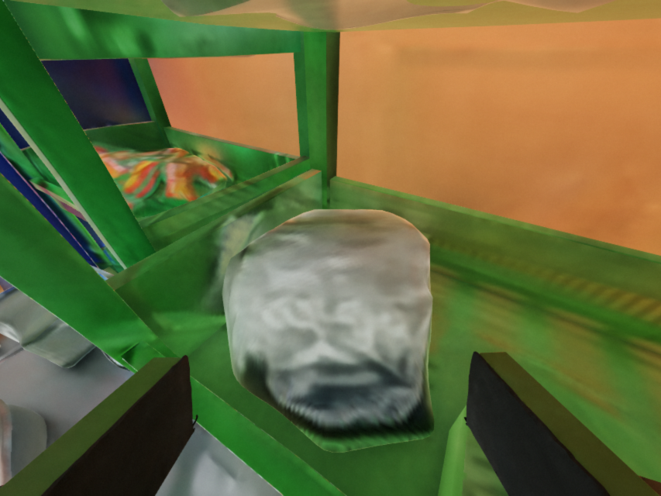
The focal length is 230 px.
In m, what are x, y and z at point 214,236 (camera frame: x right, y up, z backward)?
(-0.060, 0.006, -0.117)

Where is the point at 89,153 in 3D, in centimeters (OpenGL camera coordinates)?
(-10.3, 4.0, -9.6)

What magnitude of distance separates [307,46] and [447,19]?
90mm

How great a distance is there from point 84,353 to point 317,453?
0.366 metres

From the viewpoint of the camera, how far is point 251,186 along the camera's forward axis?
0.175m

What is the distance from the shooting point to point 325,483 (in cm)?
7.1

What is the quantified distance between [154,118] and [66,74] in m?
0.088

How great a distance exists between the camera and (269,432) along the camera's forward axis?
0.109 metres

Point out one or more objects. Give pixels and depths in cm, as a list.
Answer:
- crumpled package [319, 275]: 9.5 cm

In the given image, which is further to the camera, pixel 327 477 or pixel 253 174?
pixel 253 174

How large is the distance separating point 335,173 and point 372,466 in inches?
7.27

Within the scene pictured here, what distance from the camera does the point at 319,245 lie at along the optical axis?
103mm

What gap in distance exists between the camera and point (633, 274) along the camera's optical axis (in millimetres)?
128

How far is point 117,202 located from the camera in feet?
0.362

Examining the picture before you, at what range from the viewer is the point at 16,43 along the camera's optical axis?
7.3 centimetres

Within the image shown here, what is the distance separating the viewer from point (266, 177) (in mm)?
185

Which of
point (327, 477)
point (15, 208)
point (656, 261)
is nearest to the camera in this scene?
point (15, 208)

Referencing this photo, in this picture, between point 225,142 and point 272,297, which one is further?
point 225,142
